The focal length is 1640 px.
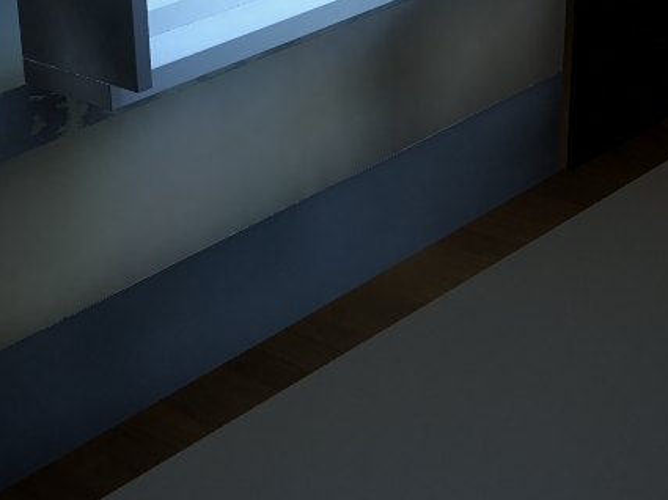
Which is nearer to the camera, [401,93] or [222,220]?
[222,220]

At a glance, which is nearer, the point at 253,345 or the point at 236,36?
the point at 236,36

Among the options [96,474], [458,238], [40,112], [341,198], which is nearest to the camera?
[40,112]

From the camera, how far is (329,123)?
6.908 feet

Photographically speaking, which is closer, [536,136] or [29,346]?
[29,346]

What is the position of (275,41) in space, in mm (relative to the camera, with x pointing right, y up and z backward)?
(-63, 226, -1777)

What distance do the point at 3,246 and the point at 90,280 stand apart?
0.142 meters

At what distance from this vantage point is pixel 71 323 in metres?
1.841

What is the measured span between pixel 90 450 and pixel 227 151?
385 millimetres

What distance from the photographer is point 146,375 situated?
1.965 metres

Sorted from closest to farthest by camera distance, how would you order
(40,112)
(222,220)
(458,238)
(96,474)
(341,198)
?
(40,112) → (96,474) → (222,220) → (341,198) → (458,238)

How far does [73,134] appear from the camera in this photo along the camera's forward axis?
69.41 inches

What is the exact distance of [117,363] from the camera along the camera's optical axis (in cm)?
191.9

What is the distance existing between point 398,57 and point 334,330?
1.226 ft

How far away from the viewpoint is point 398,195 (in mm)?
2271

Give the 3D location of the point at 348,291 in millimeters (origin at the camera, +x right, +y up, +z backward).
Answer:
(19, -57, -2240)

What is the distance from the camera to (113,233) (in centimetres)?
185.5

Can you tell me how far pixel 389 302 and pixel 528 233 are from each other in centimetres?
29.6

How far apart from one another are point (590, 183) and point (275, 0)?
34.36 inches

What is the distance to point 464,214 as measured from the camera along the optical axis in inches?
95.14

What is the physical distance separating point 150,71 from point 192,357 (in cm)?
53.4

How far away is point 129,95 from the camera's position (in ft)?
5.340

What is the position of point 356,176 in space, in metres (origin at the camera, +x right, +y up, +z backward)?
(0.029, 0.097, -2.182)
